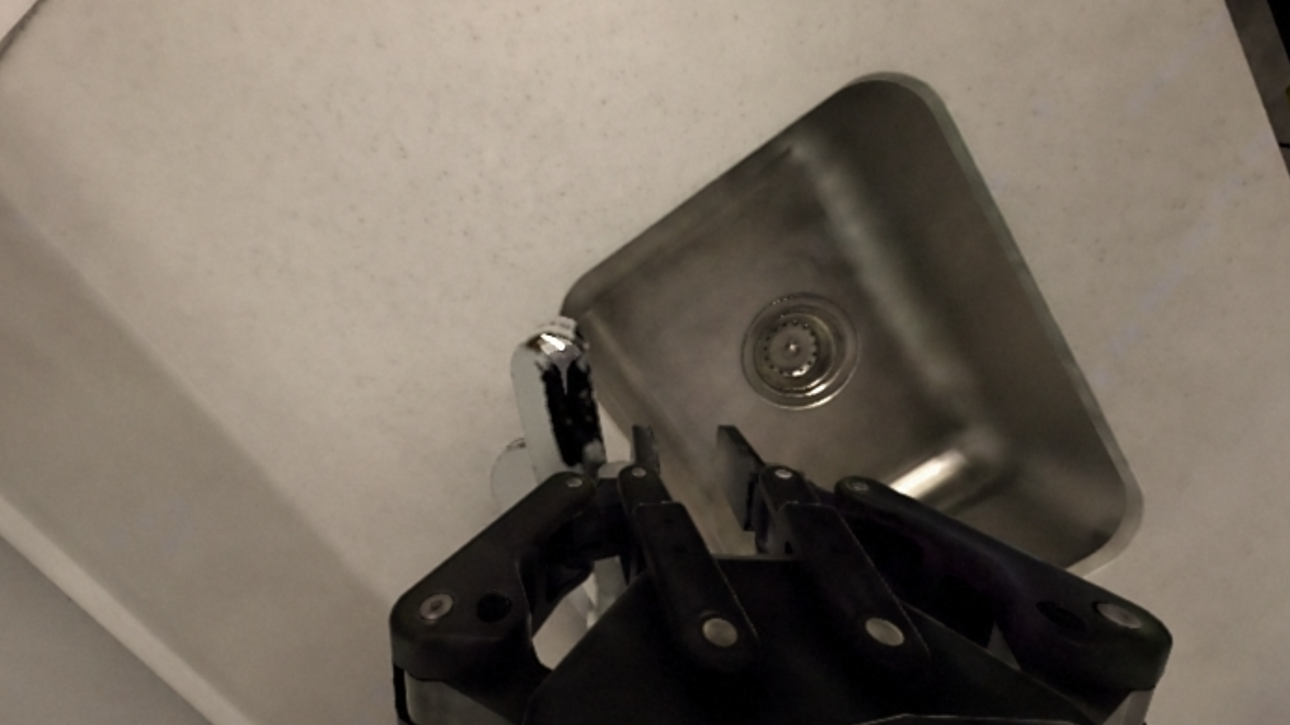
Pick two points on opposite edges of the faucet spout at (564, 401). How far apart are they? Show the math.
True size ≈ 2.4 cm
Endpoints: (518, 409), (596, 396)
Apparent size = √((596 - 518)² + (409 - 396)²) = 79 px
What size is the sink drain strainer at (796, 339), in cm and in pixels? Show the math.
True size ≈ 8.2 cm
Endpoints: (796, 311), (796, 390)
Apparent size = 390 - 311 = 79 px
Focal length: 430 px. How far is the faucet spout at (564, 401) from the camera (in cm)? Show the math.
Distance = focal length · true size / apparent size = 430 · 2.4 / 79 = 13.1 cm
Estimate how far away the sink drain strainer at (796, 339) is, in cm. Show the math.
Distance = focal length · true size / apparent size = 430 · 8.2 / 79 = 44.6 cm
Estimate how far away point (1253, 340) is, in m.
0.276
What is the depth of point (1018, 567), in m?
0.086
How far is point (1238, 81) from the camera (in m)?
0.246
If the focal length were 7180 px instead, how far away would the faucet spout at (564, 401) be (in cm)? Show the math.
Distance = focal length · true size / apparent size = 7180 · 2.4 / 79 = 218.1 cm
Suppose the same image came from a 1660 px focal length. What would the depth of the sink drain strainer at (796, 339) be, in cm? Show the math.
Distance = focal length · true size / apparent size = 1660 · 8.2 / 79 = 172.3 cm
